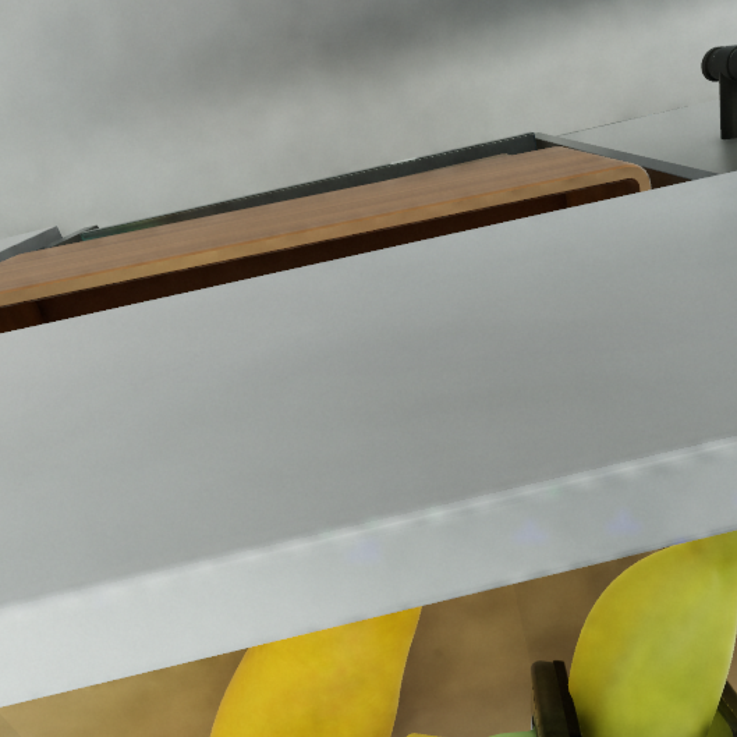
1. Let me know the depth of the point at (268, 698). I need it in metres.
0.139 metres.
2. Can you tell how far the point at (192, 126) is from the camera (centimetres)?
The depth is 60.7 centimetres.
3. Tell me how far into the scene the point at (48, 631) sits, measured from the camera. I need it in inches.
Approximately 3.3 inches.
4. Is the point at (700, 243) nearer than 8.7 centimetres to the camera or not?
no
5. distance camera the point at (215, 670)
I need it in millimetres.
The point at (215, 670) sits about 172 millimetres away.
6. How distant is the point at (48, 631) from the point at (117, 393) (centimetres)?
It comes to 6.8 centimetres.
